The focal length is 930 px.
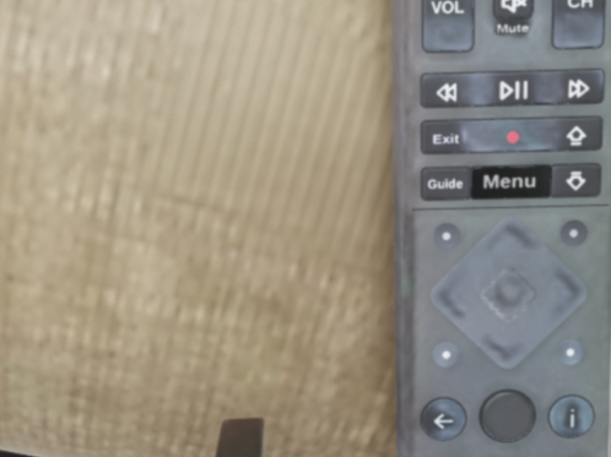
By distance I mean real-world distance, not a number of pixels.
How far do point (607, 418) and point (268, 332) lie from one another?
7.8cm

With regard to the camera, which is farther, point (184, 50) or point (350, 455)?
point (350, 455)

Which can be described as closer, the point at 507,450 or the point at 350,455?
the point at 507,450

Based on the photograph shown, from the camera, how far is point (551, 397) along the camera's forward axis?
0.648 feet

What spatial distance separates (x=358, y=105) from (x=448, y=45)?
0.03 metres

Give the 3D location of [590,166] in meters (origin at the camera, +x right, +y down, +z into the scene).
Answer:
(0.057, -0.013, 0.187)

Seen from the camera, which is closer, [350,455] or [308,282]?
[308,282]

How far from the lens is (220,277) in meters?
0.21

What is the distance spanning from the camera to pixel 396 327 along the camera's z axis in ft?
0.66

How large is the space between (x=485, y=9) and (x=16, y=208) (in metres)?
0.11

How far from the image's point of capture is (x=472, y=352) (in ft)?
0.64

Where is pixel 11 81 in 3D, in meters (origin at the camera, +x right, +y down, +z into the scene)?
(-0.061, -0.030, 0.194)

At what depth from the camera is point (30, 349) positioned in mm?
222

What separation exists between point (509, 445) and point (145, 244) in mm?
91

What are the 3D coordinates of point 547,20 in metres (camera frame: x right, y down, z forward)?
(0.047, -0.041, 0.182)

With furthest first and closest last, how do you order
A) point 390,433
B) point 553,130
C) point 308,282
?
1. point 390,433
2. point 308,282
3. point 553,130

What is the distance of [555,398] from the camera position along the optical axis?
0.20 m

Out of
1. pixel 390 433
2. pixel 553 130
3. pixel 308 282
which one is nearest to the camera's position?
pixel 553 130

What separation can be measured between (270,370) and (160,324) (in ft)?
0.09

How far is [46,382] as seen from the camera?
229 millimetres

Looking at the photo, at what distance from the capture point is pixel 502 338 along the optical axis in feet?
0.64

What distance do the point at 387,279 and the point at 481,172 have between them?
0.04 m

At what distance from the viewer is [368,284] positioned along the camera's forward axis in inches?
8.38
